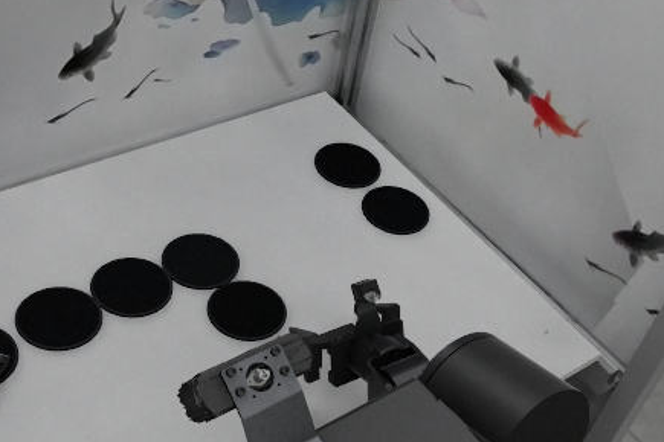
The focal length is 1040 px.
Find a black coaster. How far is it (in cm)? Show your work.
Pixel: (235, 302)
Edge pixels: (206, 310), (286, 310)
Span in pixels = 286 - 206 = 80 px
Real span ≈ 11.3 cm
Depth = focal length · real span / span in pixels = 1040 · 11.3 / 80 = 146.9 cm
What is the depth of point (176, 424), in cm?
132.6
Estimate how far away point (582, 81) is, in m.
1.49
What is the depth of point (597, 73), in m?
1.46
